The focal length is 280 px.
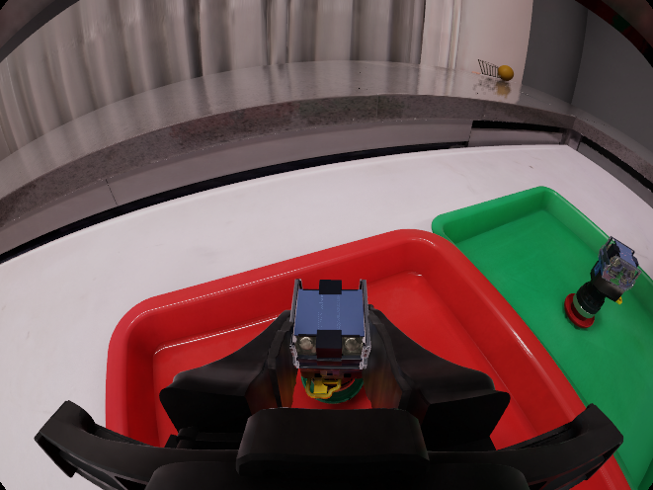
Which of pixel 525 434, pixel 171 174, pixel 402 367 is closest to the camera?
pixel 402 367

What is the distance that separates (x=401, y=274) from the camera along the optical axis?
0.708 ft

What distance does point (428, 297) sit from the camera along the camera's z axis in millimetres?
200

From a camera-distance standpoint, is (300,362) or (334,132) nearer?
(300,362)

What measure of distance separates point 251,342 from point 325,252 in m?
0.118

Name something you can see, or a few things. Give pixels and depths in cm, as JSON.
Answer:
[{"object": "red button", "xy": [612, 274], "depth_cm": 12.6}, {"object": "green button", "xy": [332, 318], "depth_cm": 9.8}]

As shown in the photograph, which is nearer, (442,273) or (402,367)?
(402,367)

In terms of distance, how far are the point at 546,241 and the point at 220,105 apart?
0.423 metres

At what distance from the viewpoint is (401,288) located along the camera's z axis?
0.207 metres

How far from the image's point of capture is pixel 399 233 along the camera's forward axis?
0.686 ft

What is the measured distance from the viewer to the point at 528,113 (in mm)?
427

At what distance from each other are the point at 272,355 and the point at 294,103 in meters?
0.297

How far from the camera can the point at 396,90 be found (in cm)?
35.3

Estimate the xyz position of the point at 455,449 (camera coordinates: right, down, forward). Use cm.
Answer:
(3.0, 4.7, 4.7)

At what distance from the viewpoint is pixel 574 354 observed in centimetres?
14.7

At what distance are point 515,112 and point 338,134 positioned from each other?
37.6 cm

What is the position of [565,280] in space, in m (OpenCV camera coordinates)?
(0.239, 0.035, 0.204)

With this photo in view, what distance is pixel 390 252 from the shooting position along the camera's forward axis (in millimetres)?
204
